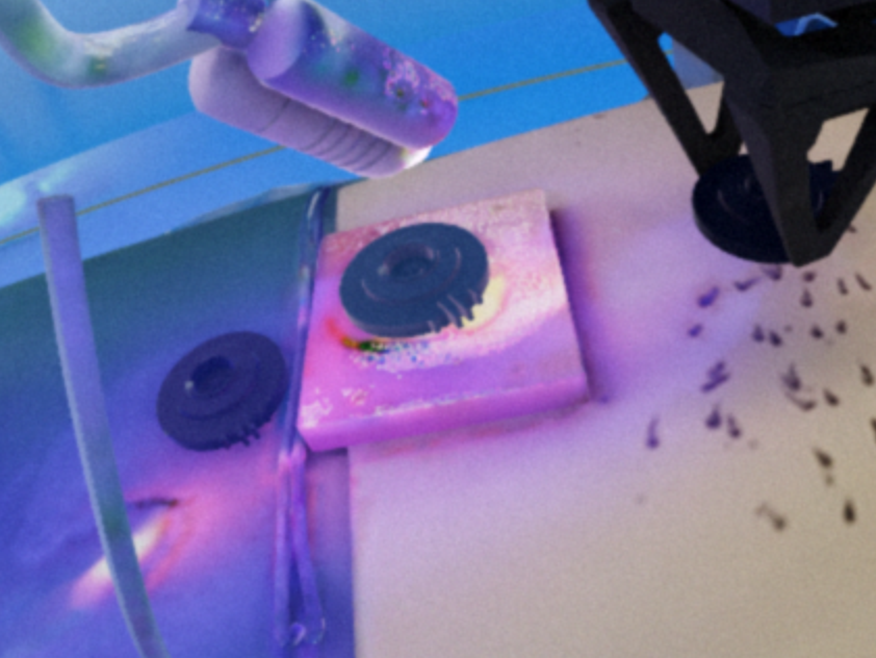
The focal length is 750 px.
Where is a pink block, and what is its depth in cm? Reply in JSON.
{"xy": [467, 365], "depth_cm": 23.4}
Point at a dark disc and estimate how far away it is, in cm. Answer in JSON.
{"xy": [398, 263], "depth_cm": 27.0}
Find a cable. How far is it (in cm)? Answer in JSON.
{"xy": [284, 625], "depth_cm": 19.5}
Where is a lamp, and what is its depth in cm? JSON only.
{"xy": [344, 115], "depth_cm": 15.6}
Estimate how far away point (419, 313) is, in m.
0.247
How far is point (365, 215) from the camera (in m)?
0.329
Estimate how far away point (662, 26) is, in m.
0.178
